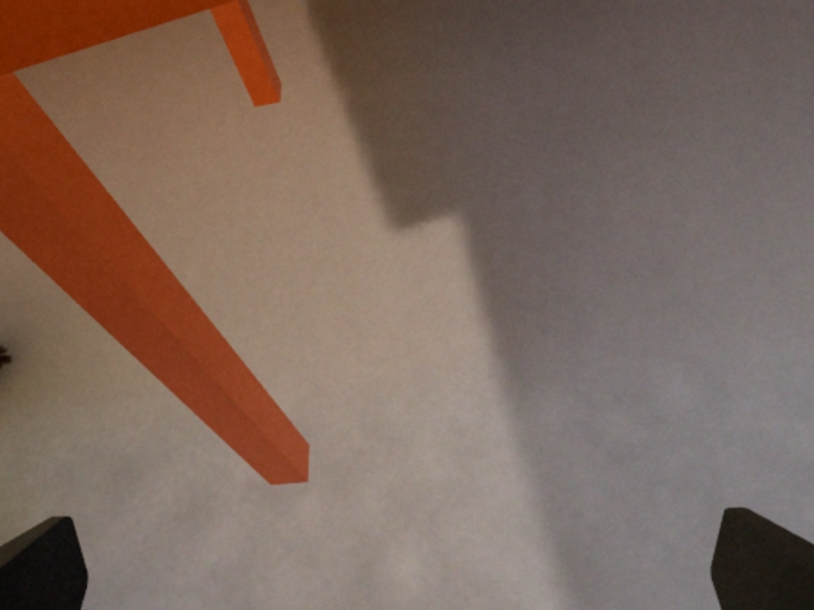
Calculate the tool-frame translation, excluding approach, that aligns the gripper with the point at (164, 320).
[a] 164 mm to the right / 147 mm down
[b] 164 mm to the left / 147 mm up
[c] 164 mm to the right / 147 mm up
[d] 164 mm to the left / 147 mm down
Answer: d
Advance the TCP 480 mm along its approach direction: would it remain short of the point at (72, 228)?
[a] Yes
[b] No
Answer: b
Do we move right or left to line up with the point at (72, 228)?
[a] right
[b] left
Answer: b
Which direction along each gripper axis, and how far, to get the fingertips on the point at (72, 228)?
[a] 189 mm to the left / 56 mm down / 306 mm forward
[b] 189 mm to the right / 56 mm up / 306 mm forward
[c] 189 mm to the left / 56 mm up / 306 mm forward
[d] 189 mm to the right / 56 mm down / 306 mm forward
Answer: a
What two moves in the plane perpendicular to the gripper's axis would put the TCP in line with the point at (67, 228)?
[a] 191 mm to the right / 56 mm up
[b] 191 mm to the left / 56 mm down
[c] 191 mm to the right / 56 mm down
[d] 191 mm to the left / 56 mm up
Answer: b
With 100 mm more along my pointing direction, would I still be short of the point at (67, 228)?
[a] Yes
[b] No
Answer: a
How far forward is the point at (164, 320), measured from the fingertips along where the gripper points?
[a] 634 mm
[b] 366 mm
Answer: b
